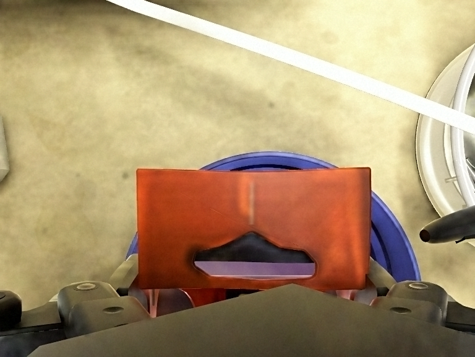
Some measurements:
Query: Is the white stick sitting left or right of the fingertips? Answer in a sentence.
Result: Horizontally, the white stick is offset from the gripper to the left.
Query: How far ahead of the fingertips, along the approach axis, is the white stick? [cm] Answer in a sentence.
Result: Projected onto the approach axis, the distance from the fingertips to the white stick comes to 2.5 centimeters.
